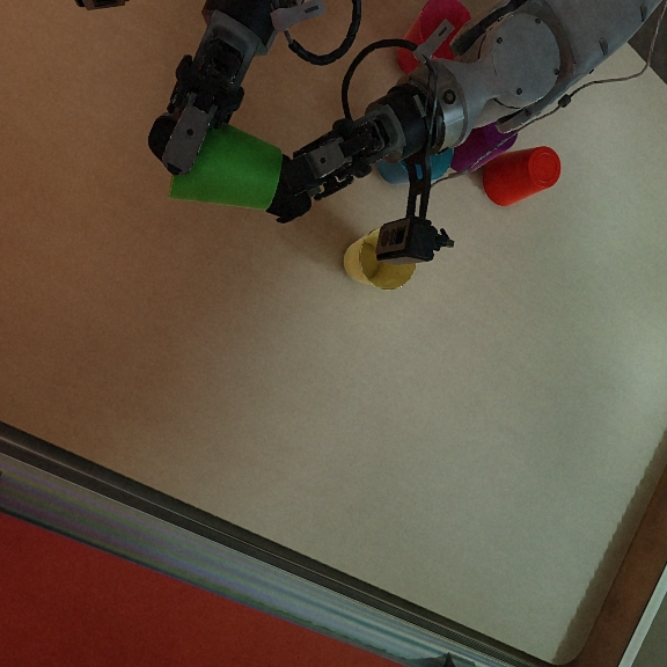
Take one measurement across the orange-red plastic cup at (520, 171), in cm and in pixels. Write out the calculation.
Physical size: about 6.4 cm
Endpoints: (511, 151), (531, 195)
Size in the image = sqrt((531 - 511)^2 + (195 - 151)^2) = 48 px
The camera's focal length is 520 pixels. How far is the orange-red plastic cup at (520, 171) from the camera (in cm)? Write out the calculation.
Distance from the camera = focal length * physical size / size in the image = 520 * 6.4 / 48 = 69.3 cm
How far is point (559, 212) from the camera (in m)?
0.781
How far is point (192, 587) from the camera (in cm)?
56.7
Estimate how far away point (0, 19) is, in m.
0.538
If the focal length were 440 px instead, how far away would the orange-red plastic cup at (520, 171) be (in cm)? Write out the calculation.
Distance from the camera = focal length * physical size / size in the image = 440 * 6.4 / 48 = 58.7 cm
